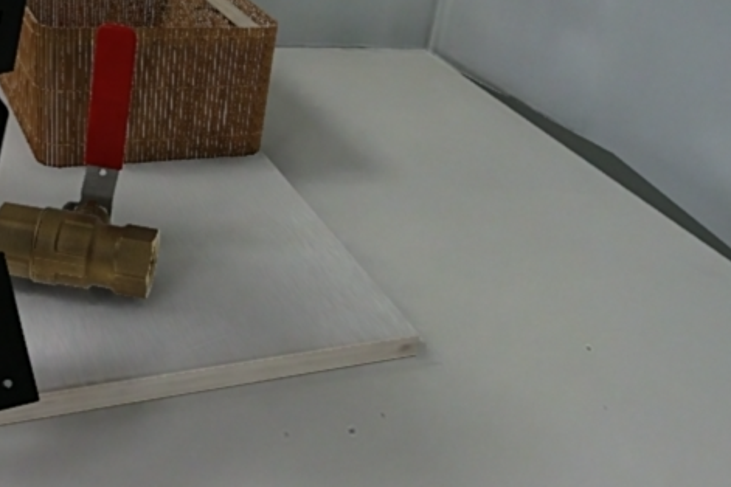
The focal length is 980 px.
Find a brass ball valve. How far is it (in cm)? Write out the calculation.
Position in the image: (112, 261)
Opposite edges: (67, 286), (108, 23)
Apparent size = √((108 - 67)² + (286 - 23)²) = 266 px
Actual size ≈ 10.6 cm
Depth = focal length × actual size / apparent size = 980 × 10.6 / 266 = 39.1 cm
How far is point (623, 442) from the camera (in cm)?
36.1
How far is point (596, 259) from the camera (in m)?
0.487
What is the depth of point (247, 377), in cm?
36.3
